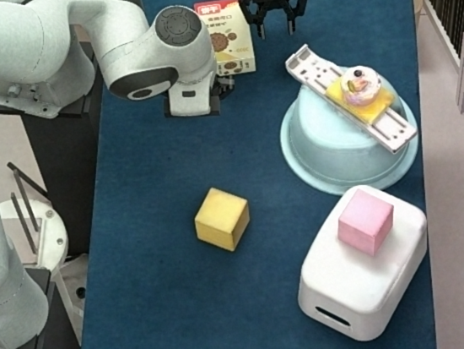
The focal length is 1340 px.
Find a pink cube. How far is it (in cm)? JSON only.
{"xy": [370, 215], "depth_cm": 221.6}
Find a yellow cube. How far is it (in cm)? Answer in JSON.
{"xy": [222, 222], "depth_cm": 234.1}
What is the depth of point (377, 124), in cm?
237.4
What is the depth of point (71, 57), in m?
2.515
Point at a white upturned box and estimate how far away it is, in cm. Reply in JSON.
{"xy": [364, 306], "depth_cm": 220.1}
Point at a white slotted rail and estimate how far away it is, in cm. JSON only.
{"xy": [398, 129], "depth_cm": 236.4}
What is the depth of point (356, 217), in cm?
221.6
